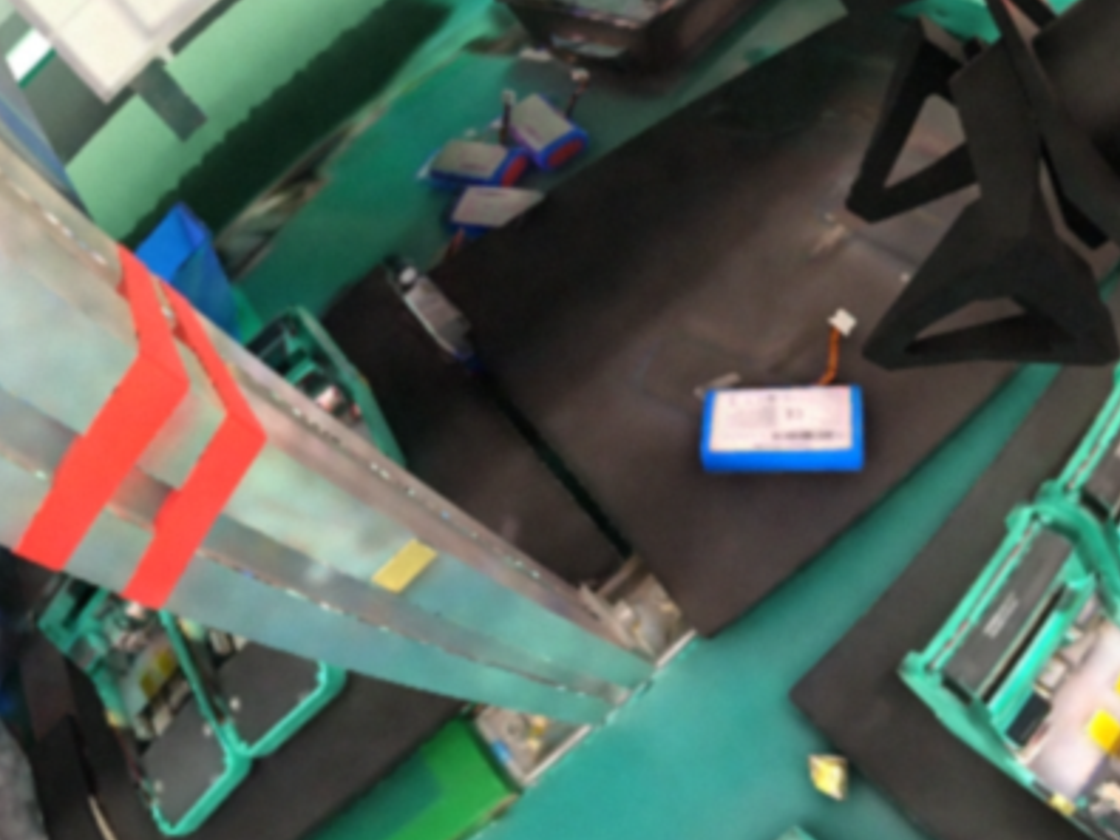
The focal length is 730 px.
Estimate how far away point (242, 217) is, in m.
0.571
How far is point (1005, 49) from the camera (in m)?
0.161
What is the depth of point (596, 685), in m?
0.281
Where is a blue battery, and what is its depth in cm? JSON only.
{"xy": [806, 432], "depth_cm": 29.2}
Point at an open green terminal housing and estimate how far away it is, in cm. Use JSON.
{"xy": [151, 671], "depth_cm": 35.3}
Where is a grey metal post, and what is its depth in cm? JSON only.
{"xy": [9, 373], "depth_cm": 7.2}
